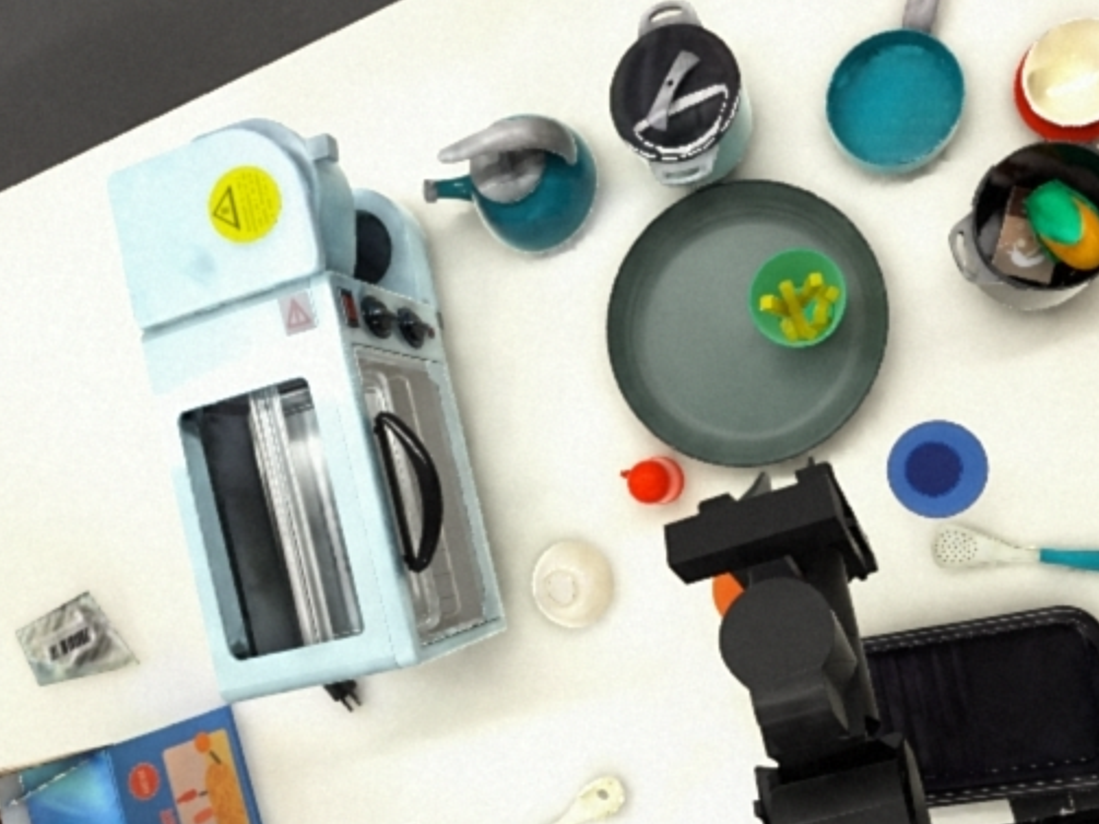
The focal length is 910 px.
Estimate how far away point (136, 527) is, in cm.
100.2
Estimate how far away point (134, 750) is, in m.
0.854
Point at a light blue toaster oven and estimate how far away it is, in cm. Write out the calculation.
Pixel: (213, 248)
Edge pixels: (244, 120), (367, 675)
Size in the image = sqrt((367 - 244)**2 + (675 - 120)**2) = 568 px
Real size ~ 44.5 cm
Distance = focal length * real size / size in the image = 910 * 44.5 / 568 = 71.3 cm
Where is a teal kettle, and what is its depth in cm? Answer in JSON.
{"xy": [547, 226], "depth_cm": 82.4}
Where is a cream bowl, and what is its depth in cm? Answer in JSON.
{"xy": [1067, 81], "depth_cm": 74.8}
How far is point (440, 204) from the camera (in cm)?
89.6
